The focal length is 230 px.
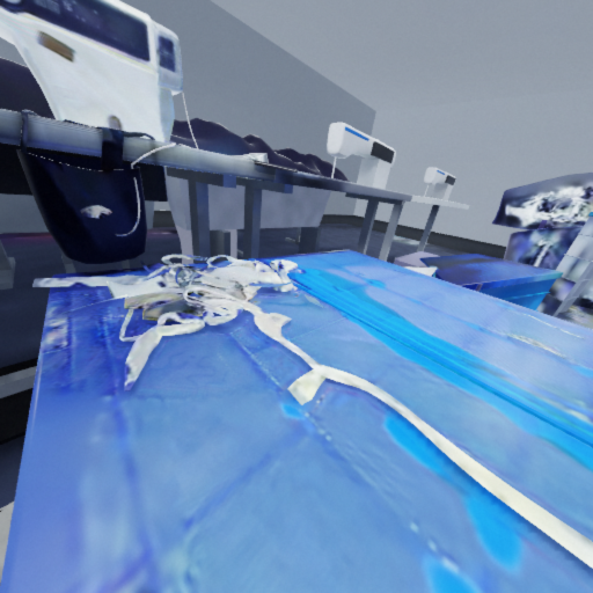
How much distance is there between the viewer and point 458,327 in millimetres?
410

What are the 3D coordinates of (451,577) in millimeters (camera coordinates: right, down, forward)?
(88, 161, 132)

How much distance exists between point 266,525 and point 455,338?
36.6cm

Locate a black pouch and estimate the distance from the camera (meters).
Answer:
(61, 217), 0.362 meters

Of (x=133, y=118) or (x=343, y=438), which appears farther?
(x=133, y=118)

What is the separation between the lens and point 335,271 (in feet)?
1.987

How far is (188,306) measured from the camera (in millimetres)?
340

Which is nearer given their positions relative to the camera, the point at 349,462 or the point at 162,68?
the point at 349,462

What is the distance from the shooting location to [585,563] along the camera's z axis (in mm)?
145

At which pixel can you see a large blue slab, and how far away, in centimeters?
(466, 323), 42.7 centimeters

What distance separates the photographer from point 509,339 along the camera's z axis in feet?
1.285

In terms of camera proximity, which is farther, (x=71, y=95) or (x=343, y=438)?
(x=71, y=95)

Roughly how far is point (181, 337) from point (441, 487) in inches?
11.60

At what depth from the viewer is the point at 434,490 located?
0.562 feet

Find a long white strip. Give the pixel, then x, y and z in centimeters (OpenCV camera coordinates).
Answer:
[476,470], at (14.1, 13.6, 18.1)

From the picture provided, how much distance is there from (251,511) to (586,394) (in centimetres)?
41.8

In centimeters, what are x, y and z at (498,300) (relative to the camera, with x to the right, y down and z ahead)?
(49.2, 1.0, 56.3)

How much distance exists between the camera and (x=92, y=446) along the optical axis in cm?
16.9

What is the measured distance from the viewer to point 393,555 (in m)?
0.137

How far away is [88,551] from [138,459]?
0.046 m
